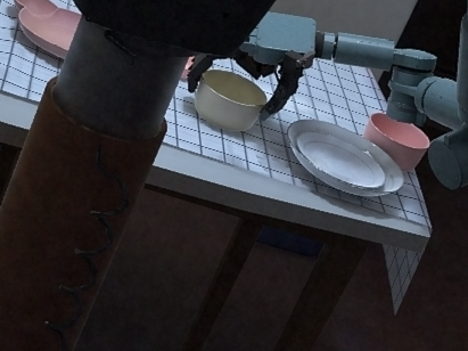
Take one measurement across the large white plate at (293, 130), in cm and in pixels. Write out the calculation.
Real size ≈ 19.7 cm
Opposite edges: (286, 131), (400, 188)
Apparent size = √((400 - 286)² + (188 - 131)²) = 127 px
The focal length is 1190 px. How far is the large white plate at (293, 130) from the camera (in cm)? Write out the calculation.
Depth = focal length × real size / apparent size = 1190 × 19.7 / 127 = 184.6 cm
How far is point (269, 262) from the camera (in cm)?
300.5
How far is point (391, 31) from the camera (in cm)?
308.5
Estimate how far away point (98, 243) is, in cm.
145.8
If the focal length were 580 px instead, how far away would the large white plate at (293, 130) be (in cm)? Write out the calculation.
Depth = focal length × real size / apparent size = 580 × 19.7 / 127 = 90.0 cm
